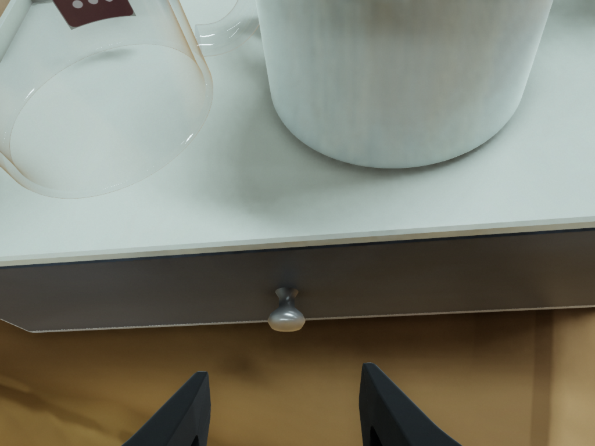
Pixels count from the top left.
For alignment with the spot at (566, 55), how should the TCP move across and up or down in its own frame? Right 3.5 inches, up 3.1 inches.
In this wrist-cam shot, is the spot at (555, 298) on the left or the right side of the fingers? Right.
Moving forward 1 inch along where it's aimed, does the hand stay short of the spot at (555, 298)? Yes.
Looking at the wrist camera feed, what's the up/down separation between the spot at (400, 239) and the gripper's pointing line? Up 1.3 inches.
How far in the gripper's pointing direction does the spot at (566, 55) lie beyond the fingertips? 2.3 inches.
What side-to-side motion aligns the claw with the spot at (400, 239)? Right 1.2 inches.
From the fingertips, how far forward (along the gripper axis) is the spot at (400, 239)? 0.7 inches.
